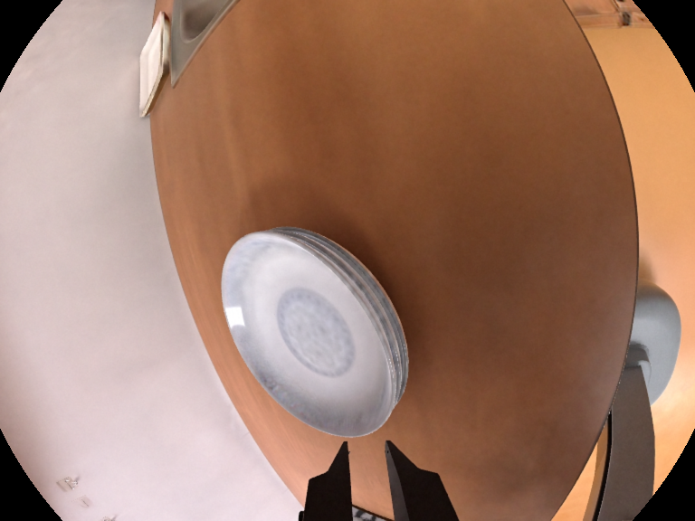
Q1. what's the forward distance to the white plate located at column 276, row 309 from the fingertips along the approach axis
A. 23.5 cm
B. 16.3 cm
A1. B

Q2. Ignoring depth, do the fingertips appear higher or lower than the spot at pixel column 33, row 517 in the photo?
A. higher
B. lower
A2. A

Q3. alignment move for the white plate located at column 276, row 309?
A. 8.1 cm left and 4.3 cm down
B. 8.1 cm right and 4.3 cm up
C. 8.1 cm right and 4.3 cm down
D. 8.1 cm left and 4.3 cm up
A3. D

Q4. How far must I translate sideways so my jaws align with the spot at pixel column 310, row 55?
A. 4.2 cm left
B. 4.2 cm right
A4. A

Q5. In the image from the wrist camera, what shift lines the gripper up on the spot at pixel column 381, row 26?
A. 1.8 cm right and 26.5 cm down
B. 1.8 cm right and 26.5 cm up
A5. B

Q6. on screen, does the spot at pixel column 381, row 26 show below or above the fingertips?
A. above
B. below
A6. A

